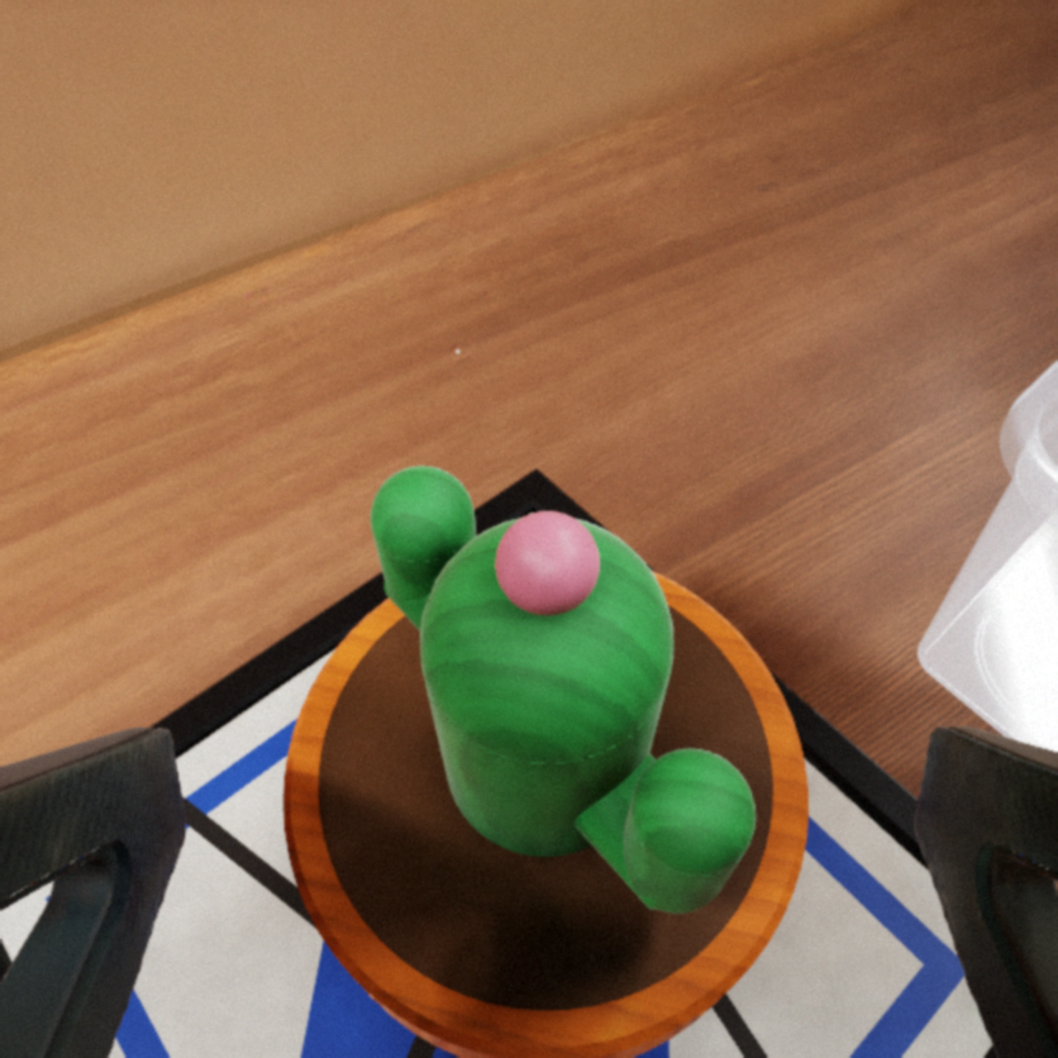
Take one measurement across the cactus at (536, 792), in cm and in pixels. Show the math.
Physical size ≈ 5.7 cm
Opposite edges: (301, 711), (796, 883)
Size in pixels = √((796 - 301)² + (883 - 711)²) = 524 px
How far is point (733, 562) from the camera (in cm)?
28.9
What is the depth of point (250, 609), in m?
0.28
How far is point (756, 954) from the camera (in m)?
0.09
